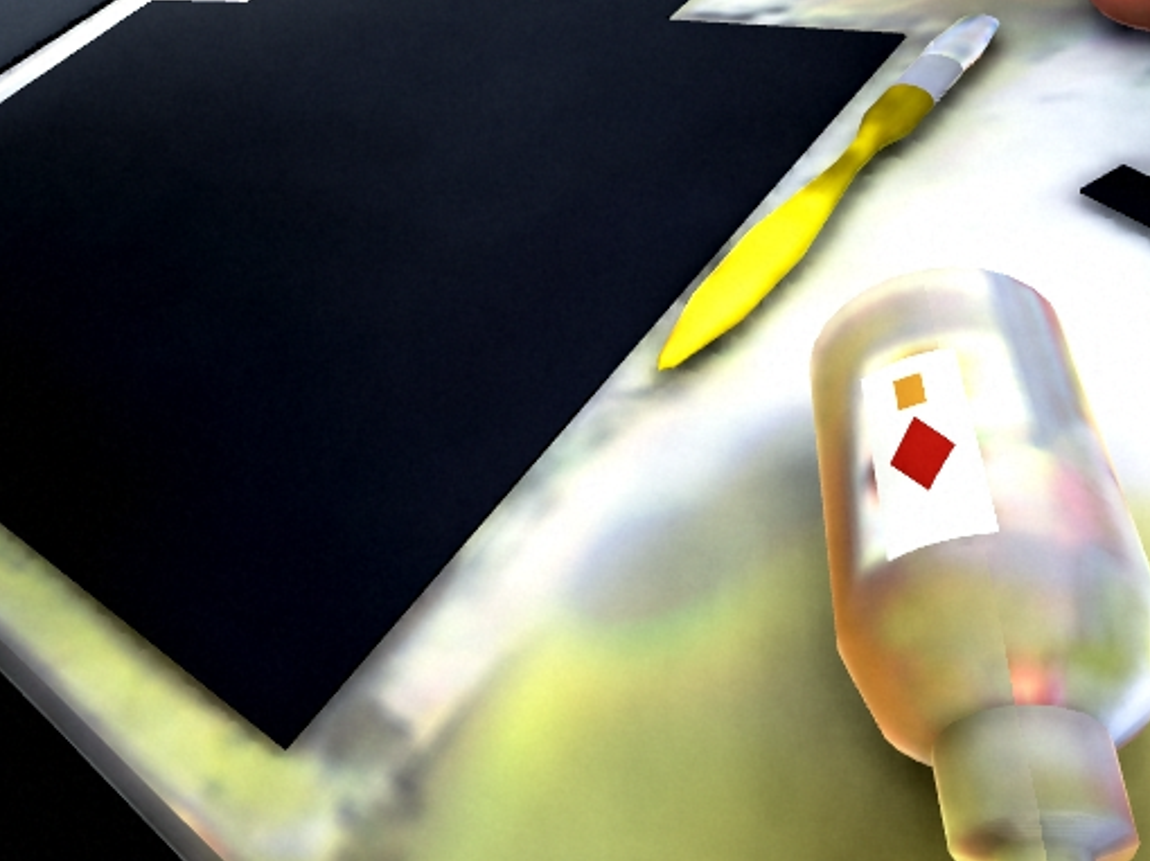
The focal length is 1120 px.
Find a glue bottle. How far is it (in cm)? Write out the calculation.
Location: (993, 433)
Opposite edges: (825, 529), (1124, 498)
Apparent size = sqrt((1124 - 825)**2 + (529 - 498)**2) = 301 px
Real size ~ 5.8 cm
Distance = focal length * real size / apparent size = 1120 * 5.8 / 301 = 21.6 cm
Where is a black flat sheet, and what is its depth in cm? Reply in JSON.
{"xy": [131, 294], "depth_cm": 51.2}
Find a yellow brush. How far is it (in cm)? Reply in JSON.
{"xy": [758, 260], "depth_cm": 36.9}
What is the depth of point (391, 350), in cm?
41.4
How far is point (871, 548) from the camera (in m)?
0.221
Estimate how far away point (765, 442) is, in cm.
32.5
